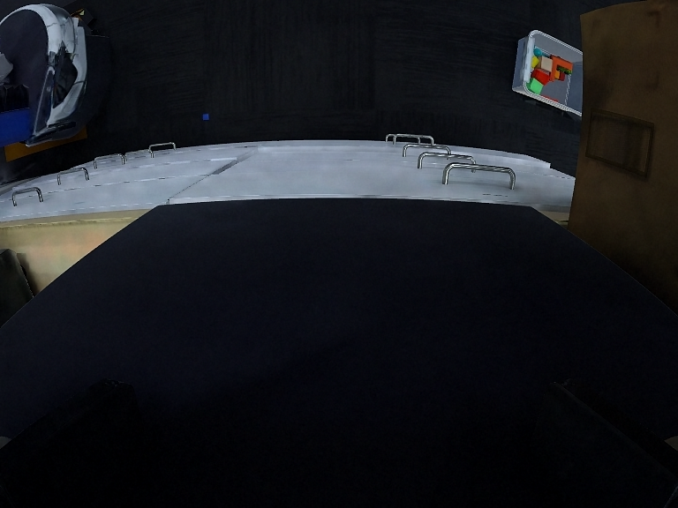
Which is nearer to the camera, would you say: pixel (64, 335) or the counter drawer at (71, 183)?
pixel (64, 335)
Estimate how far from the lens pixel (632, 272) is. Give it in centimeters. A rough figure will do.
16 cm
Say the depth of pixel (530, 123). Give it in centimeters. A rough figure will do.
102 cm
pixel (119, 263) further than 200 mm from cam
no
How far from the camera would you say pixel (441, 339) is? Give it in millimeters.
92 mm
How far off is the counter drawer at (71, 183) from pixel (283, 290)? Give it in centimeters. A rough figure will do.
69 cm
